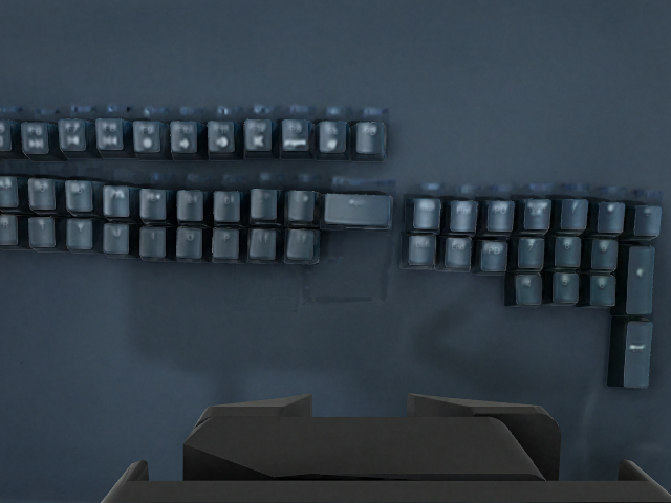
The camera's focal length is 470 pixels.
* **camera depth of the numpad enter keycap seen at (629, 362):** 234mm
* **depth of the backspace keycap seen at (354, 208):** 228mm
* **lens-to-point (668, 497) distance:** 79mm
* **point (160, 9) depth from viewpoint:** 233mm
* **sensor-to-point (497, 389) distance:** 244mm
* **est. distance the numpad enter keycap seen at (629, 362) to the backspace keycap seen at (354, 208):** 158mm
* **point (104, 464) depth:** 246mm
